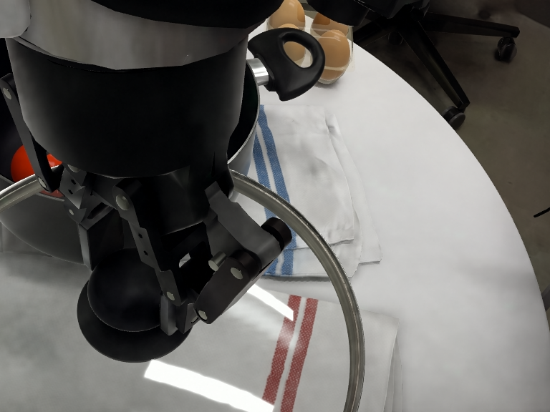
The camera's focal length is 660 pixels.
How far does the desk chair at pixel (x=417, y=24) lie from the point of view of this shot? Use a full sentence. Answer: Looking through the camera, the desk chair at pixel (x=417, y=24) is about 182.1 cm away.
Range to point (x=140, y=32)? Tell me briefly. Answer: The distance from the camera to point (x=140, y=32) is 15.2 cm.
What's the camera's distance to point (x=50, y=36)? Tell me briefly. Answer: By my estimate, point (x=50, y=36) is 15.3 cm from the camera.
I'd like the distance from the camera to point (x=85, y=169). Tell me briefly. Answer: The depth at point (x=85, y=169) is 20.0 cm.
